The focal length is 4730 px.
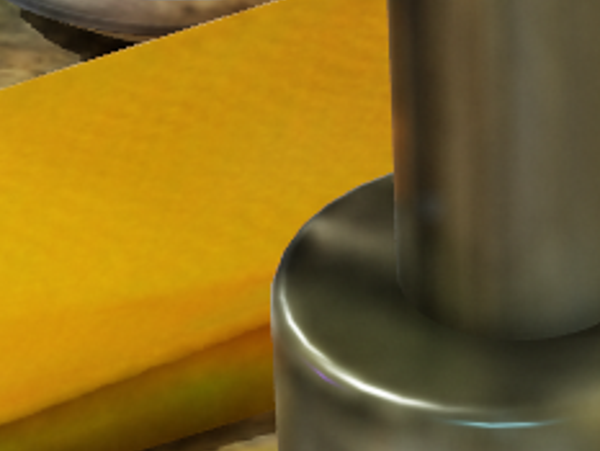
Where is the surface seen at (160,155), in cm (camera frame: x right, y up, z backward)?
(-1.9, 0.9, -63.9)

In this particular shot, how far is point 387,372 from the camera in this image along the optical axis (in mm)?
431

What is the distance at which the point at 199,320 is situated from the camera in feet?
1.999

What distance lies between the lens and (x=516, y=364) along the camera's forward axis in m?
0.431

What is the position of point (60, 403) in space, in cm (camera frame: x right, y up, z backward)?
(-3.0, -2.3, -60.1)

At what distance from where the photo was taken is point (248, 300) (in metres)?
0.612

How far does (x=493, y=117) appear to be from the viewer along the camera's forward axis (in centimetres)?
42.2

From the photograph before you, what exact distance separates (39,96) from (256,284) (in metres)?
0.056

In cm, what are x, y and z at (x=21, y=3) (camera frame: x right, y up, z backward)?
(-4.0, 3.2, -68.6)

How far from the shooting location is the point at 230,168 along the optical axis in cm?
63.5

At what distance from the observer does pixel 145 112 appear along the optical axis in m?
0.648

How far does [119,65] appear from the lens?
0.657m

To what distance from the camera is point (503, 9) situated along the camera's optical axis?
0.415 meters
